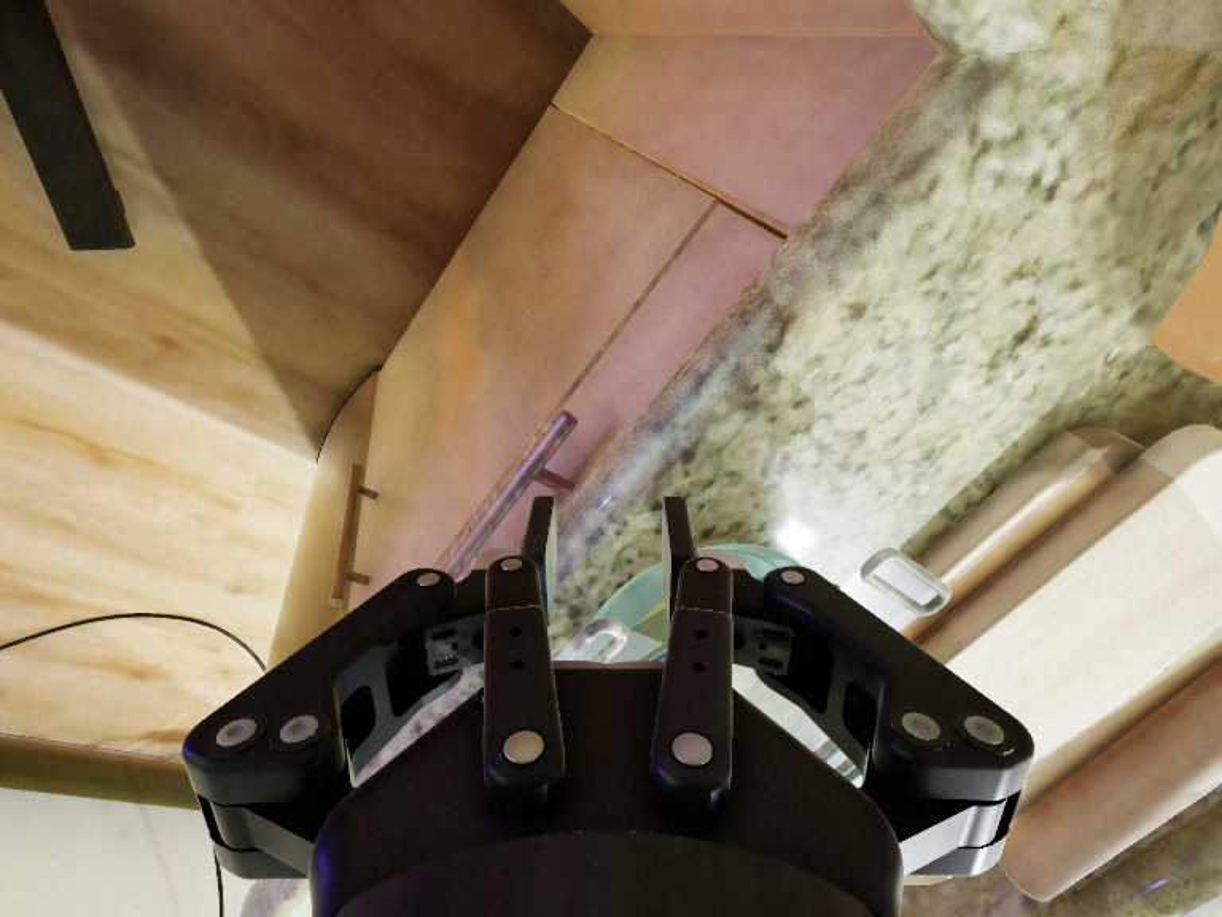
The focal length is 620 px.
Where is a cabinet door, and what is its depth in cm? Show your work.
Pixel: (543, 323)
Edge pixels: (348, 606), (636, 153)
Apparent size = √((636 − 348)² + (606 − 153)²) = 537 px
Physical size ≈ 46.2 cm
Depth = focal length × physical size / apparent size = 620 × 46.2 / 537 = 53.3 cm
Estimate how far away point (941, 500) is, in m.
0.296
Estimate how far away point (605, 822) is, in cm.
8.8
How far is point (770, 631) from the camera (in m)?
0.139
